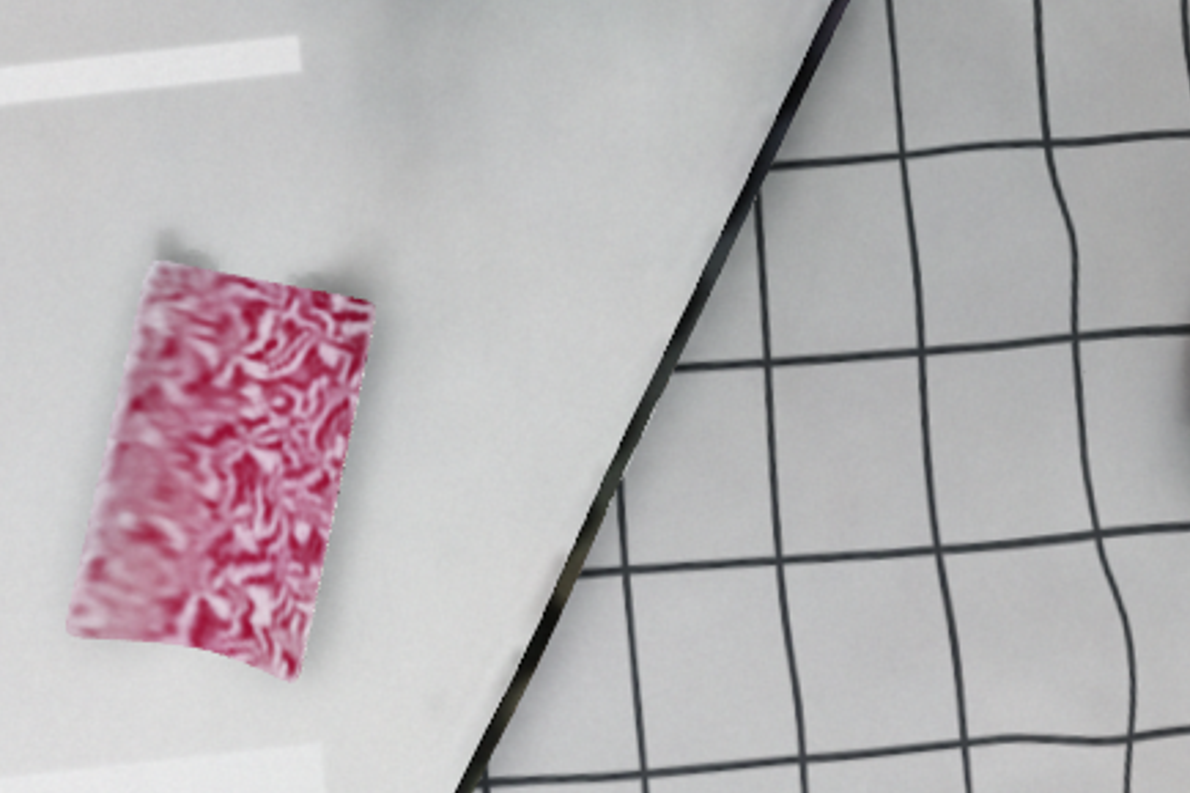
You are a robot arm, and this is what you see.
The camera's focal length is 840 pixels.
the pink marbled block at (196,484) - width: 5.5 centimeters.
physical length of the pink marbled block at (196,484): 8.7 centimeters.
